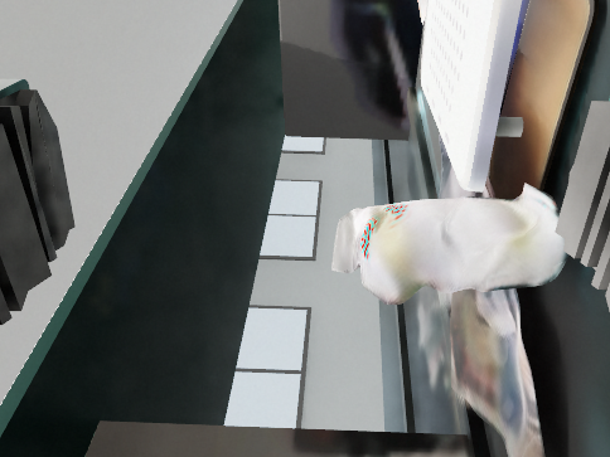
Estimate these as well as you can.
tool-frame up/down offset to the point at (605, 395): Down: 29 cm
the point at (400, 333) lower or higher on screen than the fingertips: Lower
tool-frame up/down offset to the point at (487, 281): Down: 23 cm
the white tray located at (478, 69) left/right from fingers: Right: 4 cm
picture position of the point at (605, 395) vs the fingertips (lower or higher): Lower
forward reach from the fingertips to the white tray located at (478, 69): 7 cm
